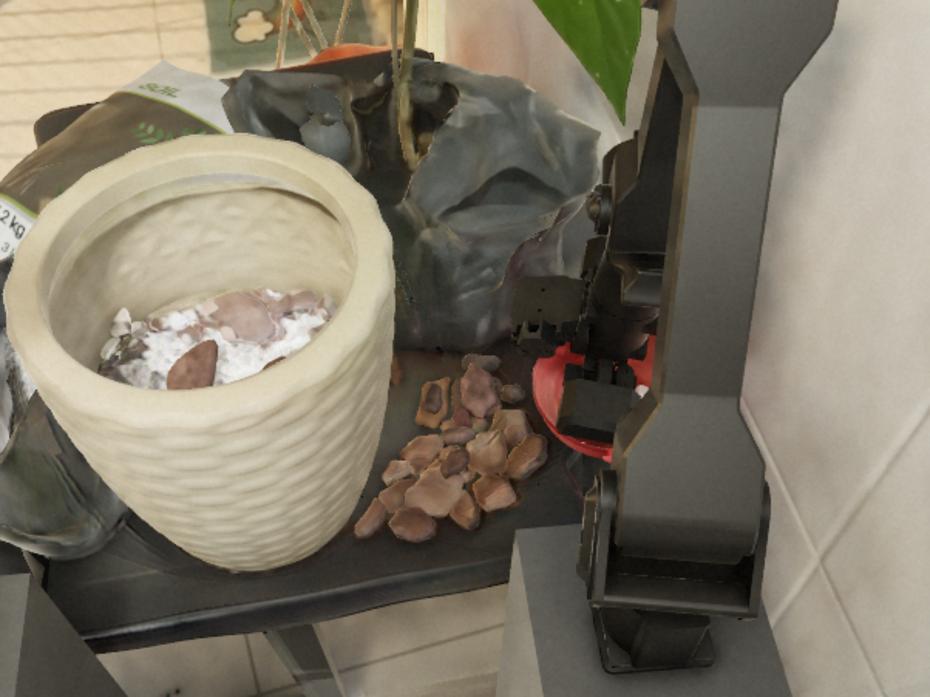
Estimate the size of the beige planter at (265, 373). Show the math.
True size ~ 30.6 cm
Opposite edges: (100, 166), (361, 492)
Apparent size = sqrt((361 - 100)**2 + (492 - 166)**2) = 418 px
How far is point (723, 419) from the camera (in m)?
0.495
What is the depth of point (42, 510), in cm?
83.8
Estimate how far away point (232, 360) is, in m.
0.828
